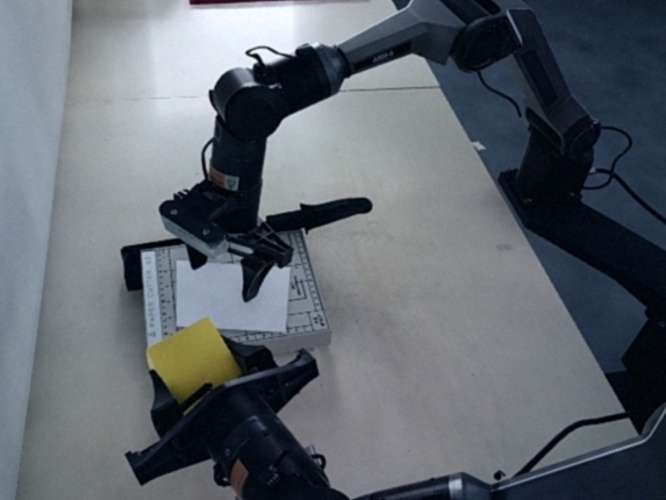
is the point at x=215, y=72 nearer to camera compared to the point at x=4, y=495
Answer in JSON.
Answer: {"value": false}
What's the camera-distance offset of the point at x=329, y=134 beyond the point at x=133, y=251? [centimetres] Answer in JSON.
Answer: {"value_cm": 25.6}
which one closer to camera, the point at x=305, y=59 or the point at x=585, y=162? Answer in JSON.
Answer: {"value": "point at x=305, y=59"}
What's the depth of the point at x=329, y=337 in this frame? [centimetres] Answer in JSON.
Answer: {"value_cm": 81.0}
Please give distance of the point at x=305, y=59 from the point at x=133, y=251. [centimetres] Answer in JSON.
Answer: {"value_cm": 37.5}
For the log: distance between the point at x=329, y=337 and the point at x=215, y=72? [centimetres] Answer in JSON.
Answer: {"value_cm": 64.8}
